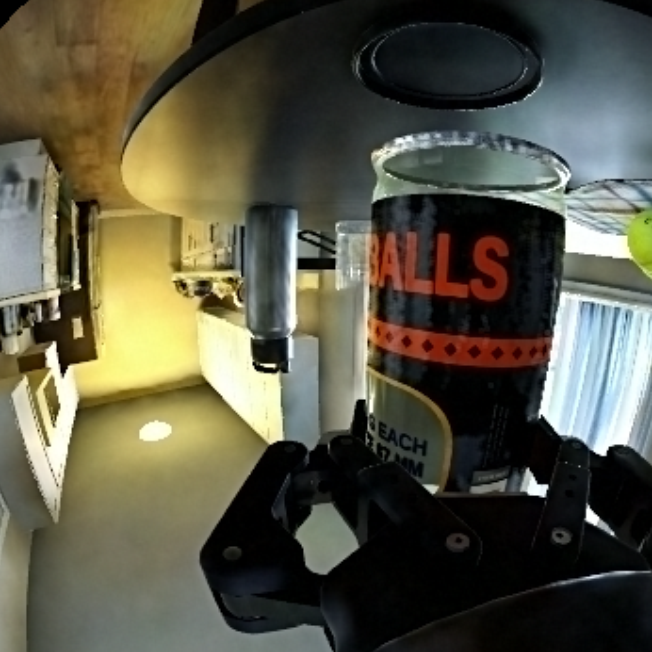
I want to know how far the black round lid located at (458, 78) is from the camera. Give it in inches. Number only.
5.1

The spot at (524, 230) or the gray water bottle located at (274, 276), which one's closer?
spot at (524, 230)

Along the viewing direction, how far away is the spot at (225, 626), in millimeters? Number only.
1224

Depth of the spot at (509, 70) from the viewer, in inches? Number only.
4.4

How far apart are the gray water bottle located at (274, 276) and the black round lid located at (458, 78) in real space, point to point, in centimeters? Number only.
43.6

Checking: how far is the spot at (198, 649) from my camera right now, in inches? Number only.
42.2

